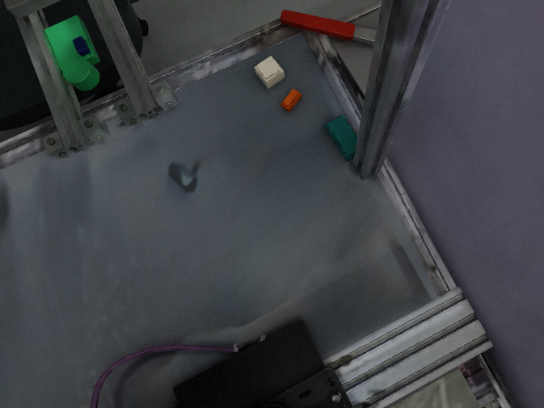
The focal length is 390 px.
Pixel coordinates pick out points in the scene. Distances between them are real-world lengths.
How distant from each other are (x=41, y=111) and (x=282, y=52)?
26.29 inches

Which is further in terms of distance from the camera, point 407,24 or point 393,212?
point 393,212

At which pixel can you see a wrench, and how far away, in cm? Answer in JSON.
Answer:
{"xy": [328, 24], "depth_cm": 60.2}

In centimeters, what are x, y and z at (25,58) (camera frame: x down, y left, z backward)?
(-33.6, 56.0, -100.3)

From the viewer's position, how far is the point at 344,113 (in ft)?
1.897

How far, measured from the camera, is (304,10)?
1.482 metres

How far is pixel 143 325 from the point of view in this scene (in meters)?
0.551

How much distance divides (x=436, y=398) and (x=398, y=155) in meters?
0.320

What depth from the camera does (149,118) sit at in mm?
619

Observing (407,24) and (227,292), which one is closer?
(407,24)

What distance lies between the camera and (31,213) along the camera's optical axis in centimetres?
61.4

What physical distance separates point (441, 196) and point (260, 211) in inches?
9.80

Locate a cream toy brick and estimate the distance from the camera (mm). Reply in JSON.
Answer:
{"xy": [268, 69], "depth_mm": 586}

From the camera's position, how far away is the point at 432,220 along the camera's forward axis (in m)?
0.495

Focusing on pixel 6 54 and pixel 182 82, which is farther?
pixel 6 54

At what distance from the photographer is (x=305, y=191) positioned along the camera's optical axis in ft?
1.835

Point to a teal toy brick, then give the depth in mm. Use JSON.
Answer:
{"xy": [345, 143], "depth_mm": 551}

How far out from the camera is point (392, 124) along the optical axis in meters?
0.381

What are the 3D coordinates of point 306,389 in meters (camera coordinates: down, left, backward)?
(0.228, -0.045, -0.480)

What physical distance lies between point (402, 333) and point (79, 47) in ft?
2.028
